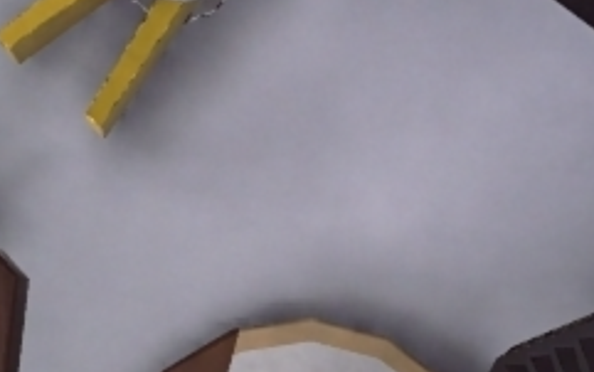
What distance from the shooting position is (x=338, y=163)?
27.7 centimetres

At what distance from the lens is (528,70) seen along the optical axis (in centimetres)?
28.3

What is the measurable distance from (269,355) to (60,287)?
0.048m

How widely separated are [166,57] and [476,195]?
0.252ft

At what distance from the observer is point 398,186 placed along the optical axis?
277 millimetres

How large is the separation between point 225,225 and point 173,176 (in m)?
0.016

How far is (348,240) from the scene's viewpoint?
0.275m

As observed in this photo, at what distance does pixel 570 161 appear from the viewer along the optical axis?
282 millimetres

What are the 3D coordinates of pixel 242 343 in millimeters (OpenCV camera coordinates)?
(-11, 34, 261)

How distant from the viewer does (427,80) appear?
0.281 m

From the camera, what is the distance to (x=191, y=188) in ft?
0.895

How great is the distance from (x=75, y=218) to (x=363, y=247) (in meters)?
0.064

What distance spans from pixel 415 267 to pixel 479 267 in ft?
0.049

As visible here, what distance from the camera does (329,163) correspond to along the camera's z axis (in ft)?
0.907

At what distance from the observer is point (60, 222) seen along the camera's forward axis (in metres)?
0.269

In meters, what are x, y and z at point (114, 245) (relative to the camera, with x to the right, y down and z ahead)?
(-0.040, 0.013, 0.270)

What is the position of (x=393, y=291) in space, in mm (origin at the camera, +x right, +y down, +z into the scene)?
(22, 24, 275)

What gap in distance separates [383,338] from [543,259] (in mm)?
43
